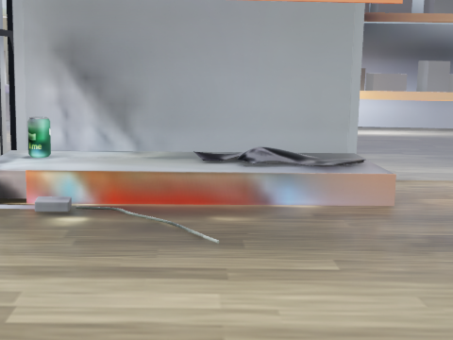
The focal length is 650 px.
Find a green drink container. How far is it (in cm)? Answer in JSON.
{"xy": [41, 129], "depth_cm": 189.4}
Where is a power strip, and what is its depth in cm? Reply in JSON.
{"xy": [65, 207], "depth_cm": 161.1}
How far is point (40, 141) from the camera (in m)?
1.90
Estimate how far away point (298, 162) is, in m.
1.84
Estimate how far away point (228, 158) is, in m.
1.88
